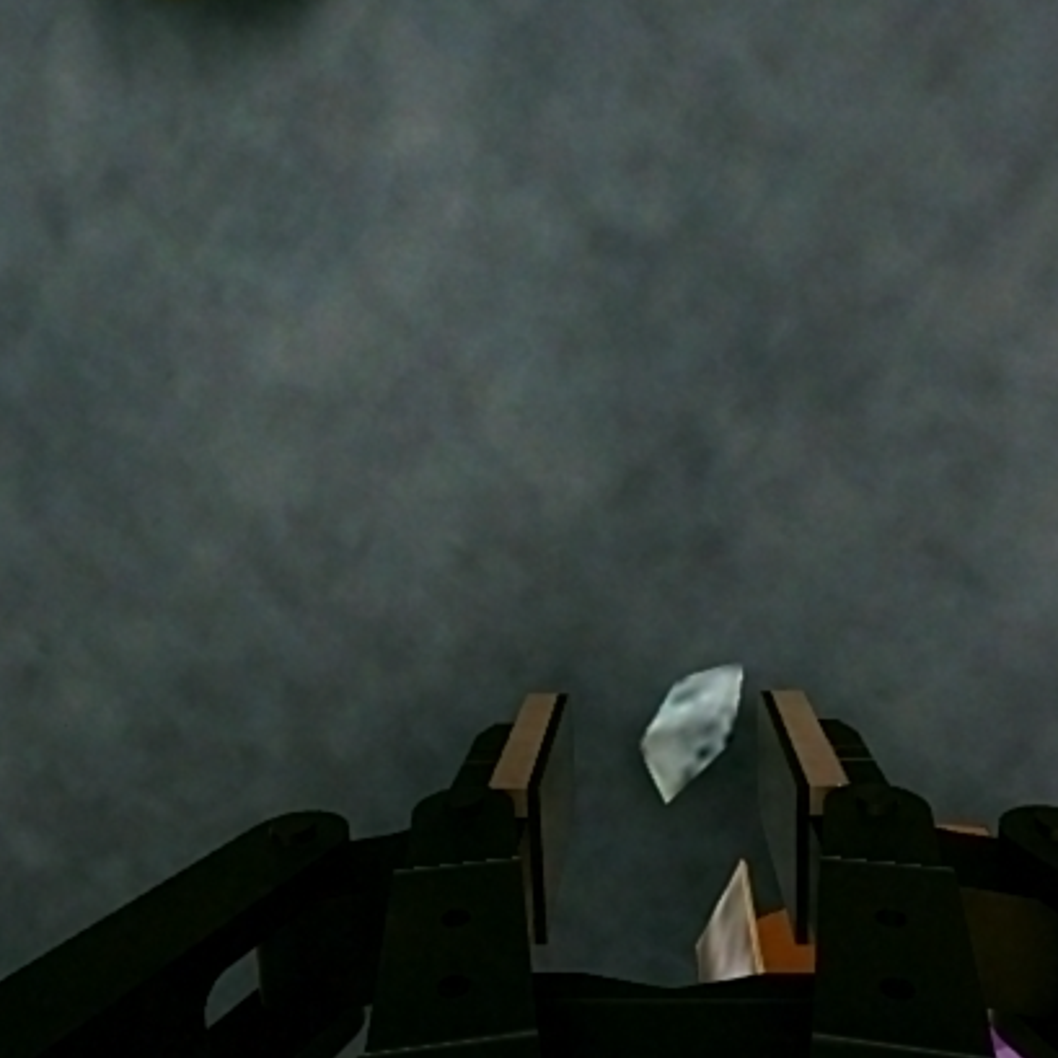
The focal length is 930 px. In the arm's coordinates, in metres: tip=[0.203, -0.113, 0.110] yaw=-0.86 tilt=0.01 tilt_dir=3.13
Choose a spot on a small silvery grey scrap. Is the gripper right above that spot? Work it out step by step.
Small silvery grey scrap: pixel (671, 746)
Spot straight below the gripper: (665, 735)
Error right in the picture ~ 0.001 m
Error up in the picture ~ -0.002 m
Picture right, in the arm's axes = (cos(yaw), sin(yaw)) = (cos(-0.86), sin(-0.86)) = (0.652, -0.758)
Picture up, in the arm's axes = (-sin(yaw), cos(yaw)) = (0.758, 0.652)
Move = error right * picture right + error up * picture up = 0.001 * (0.652, -0.758) + (-0.002) * (0.758, 0.652) = (-0.001, -0.002) m
Goal = tip + move = (0.203, -0.113) + (-0.001, -0.002) = (0.202, -0.115) m
Length of the move = sqrt((-0.001)**2 + (-0.002)**2) = 0.002 m
Lined up (within 0.02 m)? 0.002 < 0.02, so yes
